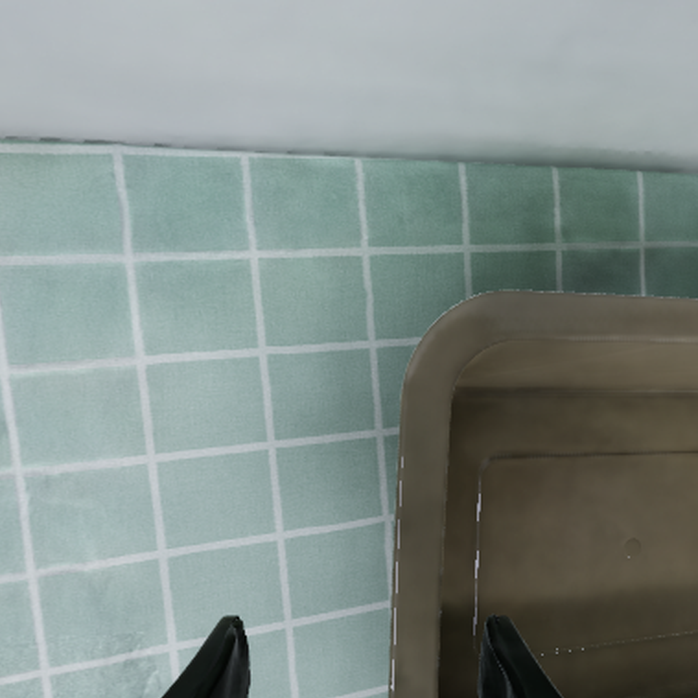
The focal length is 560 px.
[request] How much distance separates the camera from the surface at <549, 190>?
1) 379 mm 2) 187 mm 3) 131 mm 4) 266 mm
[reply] 4
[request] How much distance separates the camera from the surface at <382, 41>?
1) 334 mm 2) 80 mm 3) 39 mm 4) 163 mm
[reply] 4
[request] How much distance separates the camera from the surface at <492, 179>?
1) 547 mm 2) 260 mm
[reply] 2
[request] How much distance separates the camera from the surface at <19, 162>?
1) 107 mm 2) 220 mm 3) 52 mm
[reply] 2
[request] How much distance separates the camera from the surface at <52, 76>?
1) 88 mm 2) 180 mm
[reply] 2
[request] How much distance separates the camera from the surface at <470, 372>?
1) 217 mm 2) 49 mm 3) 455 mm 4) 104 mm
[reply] 1
